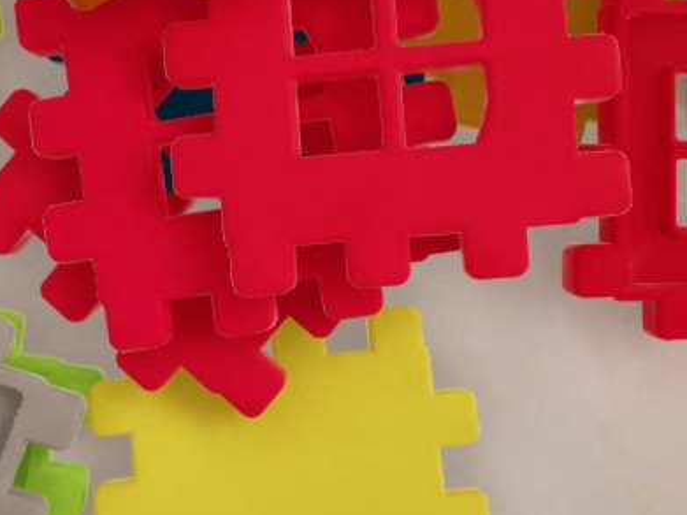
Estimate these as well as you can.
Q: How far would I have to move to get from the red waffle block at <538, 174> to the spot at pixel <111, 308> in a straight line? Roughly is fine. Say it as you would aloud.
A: six centimetres
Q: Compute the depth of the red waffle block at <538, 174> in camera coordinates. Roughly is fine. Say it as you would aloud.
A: ten centimetres
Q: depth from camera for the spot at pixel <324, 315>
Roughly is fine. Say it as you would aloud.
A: eleven centimetres
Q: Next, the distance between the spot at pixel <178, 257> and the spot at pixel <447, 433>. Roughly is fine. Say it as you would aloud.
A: five centimetres
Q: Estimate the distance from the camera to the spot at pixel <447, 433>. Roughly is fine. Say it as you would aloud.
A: twelve centimetres
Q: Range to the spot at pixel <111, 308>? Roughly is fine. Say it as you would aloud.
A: eleven centimetres
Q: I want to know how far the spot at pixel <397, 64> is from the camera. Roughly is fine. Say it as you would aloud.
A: ten centimetres
